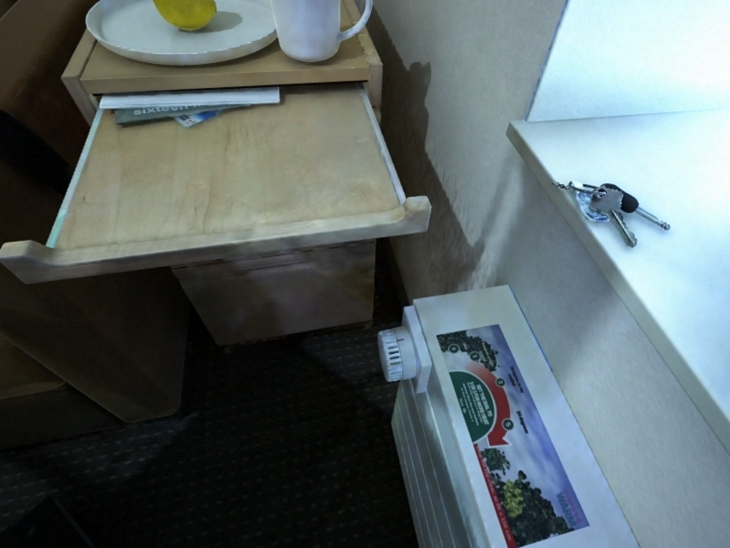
Operator: Quick one: depth of the open drawer located at (143,174), in inches?
Robot: 18.1
Operator: what depth is the keys located at (589,205) at
[inches]
Robot: 12.2
Operator: The spot at (109,145) from the papers located at (108,98), distance, in inches?
Robot: 3.4
Operator: How far away from the viewer does the papers located at (108,98) sit, in inches?
Robot: 20.9
